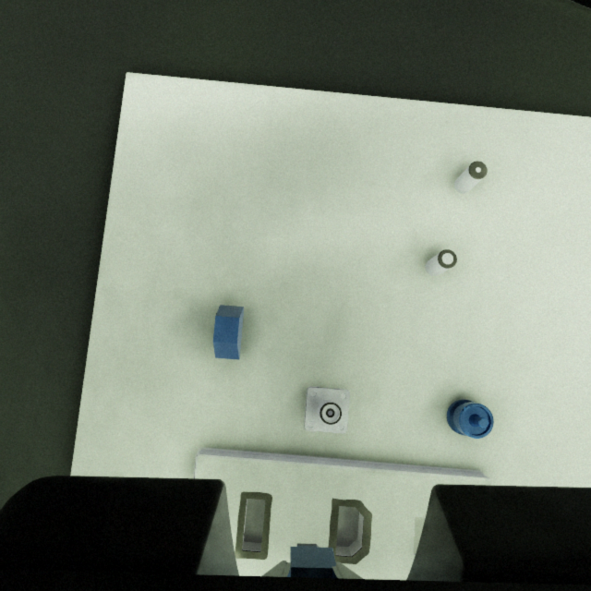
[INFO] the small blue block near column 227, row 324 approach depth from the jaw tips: 7 centimeters
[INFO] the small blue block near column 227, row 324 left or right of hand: left
